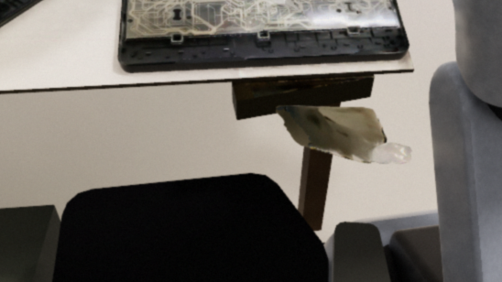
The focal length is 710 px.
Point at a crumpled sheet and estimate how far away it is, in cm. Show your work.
Position in the image: (337, 124)
Endpoints: (343, 157), (344, 107)
Size in the image = √((344 - 343)² + (157 - 107)²) = 50 px
Physical size ≈ 8.0 cm
Depth = focal length × physical size / size in the image = 710 × 8.0 / 50 = 113.6 cm
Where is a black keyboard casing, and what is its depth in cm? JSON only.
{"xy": [290, 51], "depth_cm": 111.4}
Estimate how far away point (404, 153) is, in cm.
110.6
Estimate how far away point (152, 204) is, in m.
1.248
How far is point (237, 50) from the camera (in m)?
1.113
